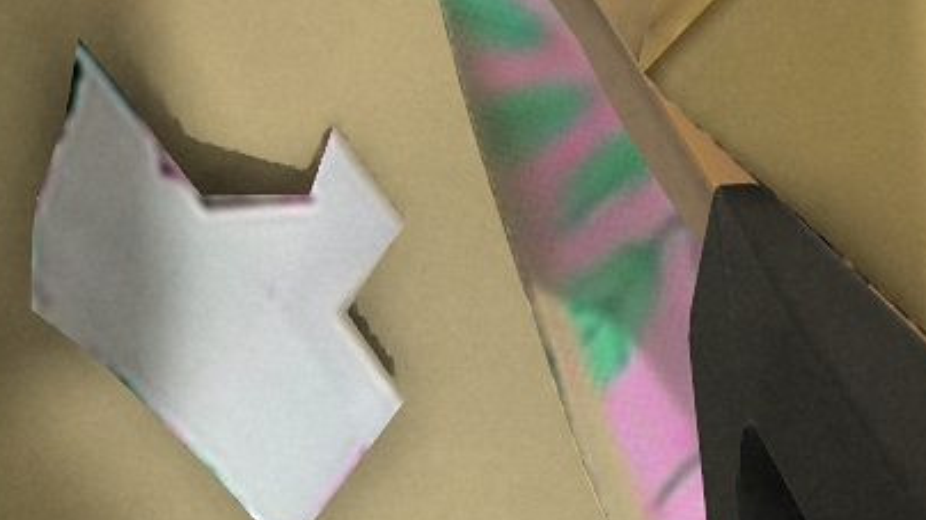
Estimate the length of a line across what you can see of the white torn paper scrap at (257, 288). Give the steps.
Real size ≈ 6.5 cm
Edge pixels: (66, 109), (393, 416)
Apparent size = sqrt((393 - 66)^2 + (416 - 109)^2) = 449 px
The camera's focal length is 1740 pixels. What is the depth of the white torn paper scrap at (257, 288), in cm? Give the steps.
Depth = focal length * real size / apparent size = 1740 * 6.5 / 449 = 25.2 cm
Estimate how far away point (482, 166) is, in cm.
25.1
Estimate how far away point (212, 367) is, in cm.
24.0
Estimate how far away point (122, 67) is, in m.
0.252
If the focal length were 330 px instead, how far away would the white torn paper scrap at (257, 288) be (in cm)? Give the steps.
Depth = focal length * real size / apparent size = 330 * 6.5 / 449 = 4.8 cm
